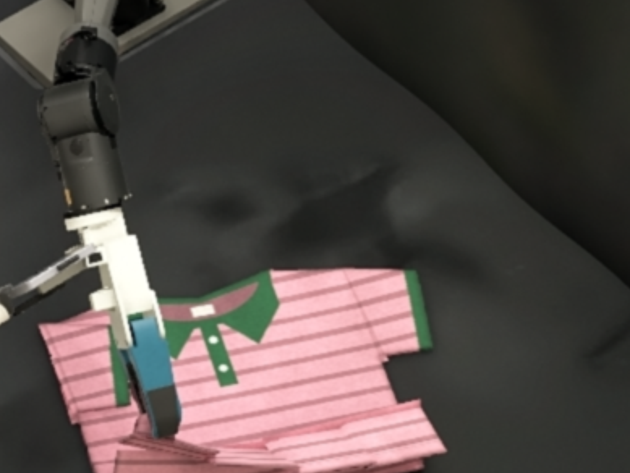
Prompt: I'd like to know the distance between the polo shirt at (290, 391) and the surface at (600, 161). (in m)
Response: 0.39

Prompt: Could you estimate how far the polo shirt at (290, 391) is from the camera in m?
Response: 3.95

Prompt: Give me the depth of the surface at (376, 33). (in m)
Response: 4.20

